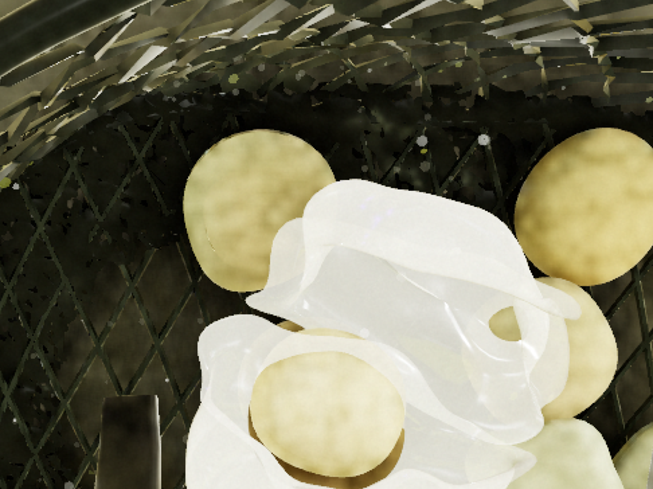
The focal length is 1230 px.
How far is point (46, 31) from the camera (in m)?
0.079
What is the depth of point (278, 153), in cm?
18.4
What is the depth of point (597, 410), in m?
0.212
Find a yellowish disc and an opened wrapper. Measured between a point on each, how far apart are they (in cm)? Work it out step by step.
Yellowish disc: pixel (601, 202), depth ≈ 18.8 cm
Opened wrapper: pixel (366, 281), depth ≈ 19.1 cm
Offset across the image ≈ 3.7 cm
Depth offset = 19.1 - 18.8 = 0.3 cm
Total distance = √(offset across the image² + depth offset²) = √(3.7² + 0.3²) = 3.7 cm
